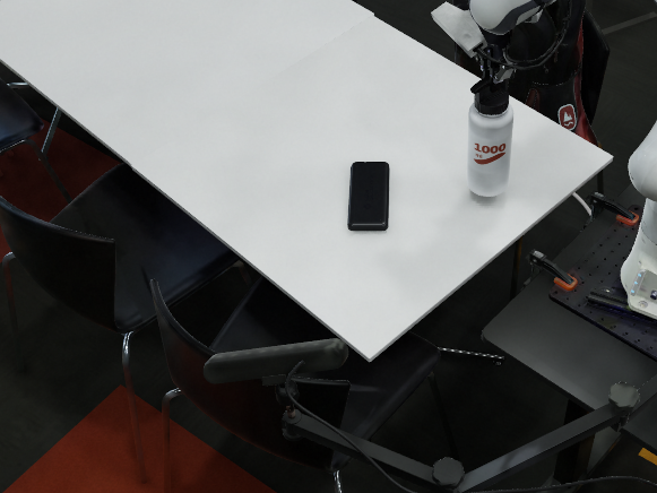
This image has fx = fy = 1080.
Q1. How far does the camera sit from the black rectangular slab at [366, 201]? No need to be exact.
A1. It's roughly 2.3 m from the lens.

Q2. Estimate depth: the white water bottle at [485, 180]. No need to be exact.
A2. Roughly 2.2 m from the viewpoint.

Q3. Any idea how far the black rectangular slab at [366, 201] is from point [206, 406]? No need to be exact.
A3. Approximately 0.5 m.

